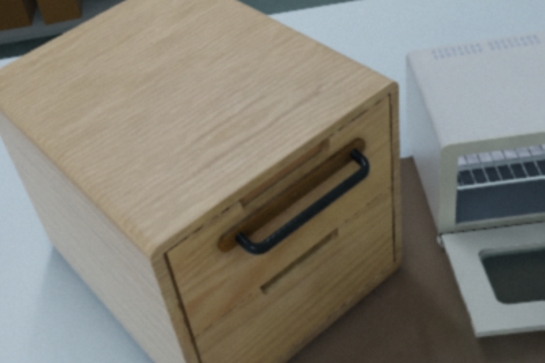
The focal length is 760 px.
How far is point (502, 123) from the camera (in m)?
0.950
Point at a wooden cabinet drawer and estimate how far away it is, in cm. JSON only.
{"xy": [211, 236], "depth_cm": 75.4}
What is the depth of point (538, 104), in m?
0.964
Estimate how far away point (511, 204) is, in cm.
104.5
